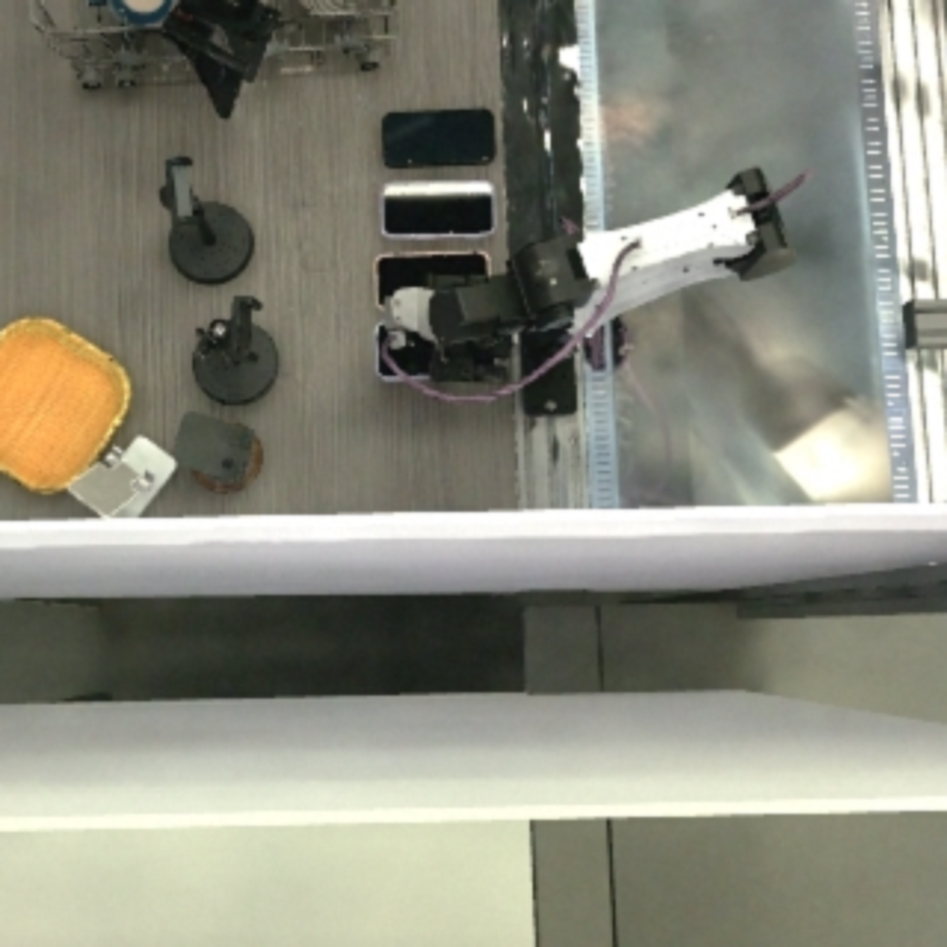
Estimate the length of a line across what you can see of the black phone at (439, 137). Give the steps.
Physical span ≈ 14.9 cm
Opposite edges: (382, 140), (494, 135)
Span in the image = √((494 - 382)² + (140 - 135)²) = 112 px
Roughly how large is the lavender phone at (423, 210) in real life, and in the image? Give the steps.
Physical span ≈ 14.8 cm
Opposite edges: (382, 210), (494, 210)
Span in the image = 494 - 382 = 112 px
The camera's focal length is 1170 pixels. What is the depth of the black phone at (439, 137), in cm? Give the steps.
Depth = focal length · physical span / span in the image = 1170 · 14.9 / 112 = 155.7 cm
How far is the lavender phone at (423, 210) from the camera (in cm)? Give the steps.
Depth = focal length · physical span / span in the image = 1170 · 14.8 / 112 = 154.6 cm
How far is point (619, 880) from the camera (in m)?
1.440
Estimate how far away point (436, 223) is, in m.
1.548
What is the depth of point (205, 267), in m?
1.541
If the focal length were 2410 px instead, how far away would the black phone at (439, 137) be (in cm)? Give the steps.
Depth = focal length · physical span / span in the image = 2410 · 14.9 / 112 = 320.6 cm
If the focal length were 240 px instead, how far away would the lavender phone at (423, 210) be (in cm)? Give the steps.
Depth = focal length · physical span / span in the image = 240 · 14.8 / 112 = 31.7 cm
